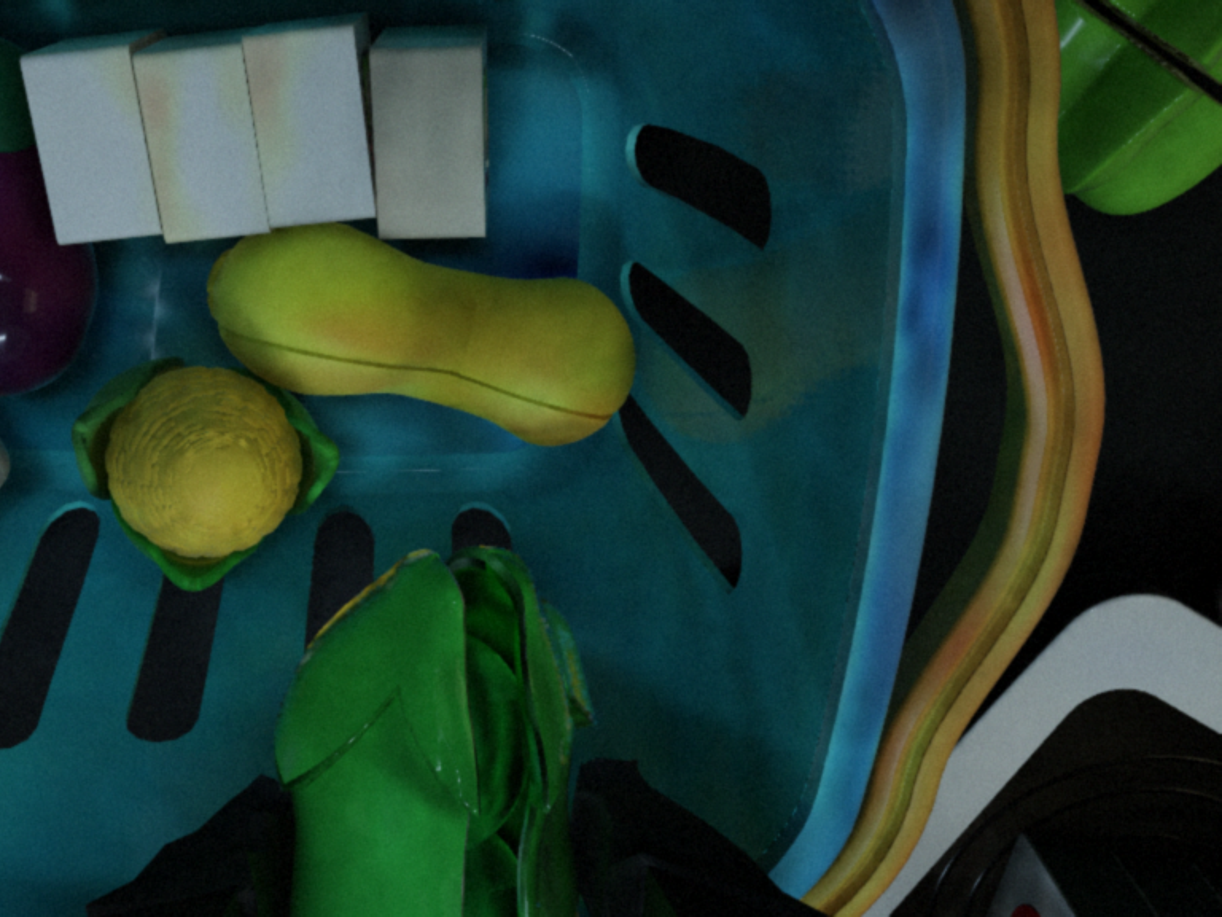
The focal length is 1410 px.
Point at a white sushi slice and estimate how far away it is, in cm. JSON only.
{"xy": [191, 195], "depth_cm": 27.6}
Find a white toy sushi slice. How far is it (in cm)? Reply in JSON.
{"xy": [96, 93], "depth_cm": 26.9}
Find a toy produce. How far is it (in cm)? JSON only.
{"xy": [368, 304], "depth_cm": 27.0}
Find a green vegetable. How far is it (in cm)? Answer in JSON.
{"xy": [382, 739], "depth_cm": 13.8}
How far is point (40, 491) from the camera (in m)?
0.336
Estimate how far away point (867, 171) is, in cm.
19.1
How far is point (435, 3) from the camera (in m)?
0.294
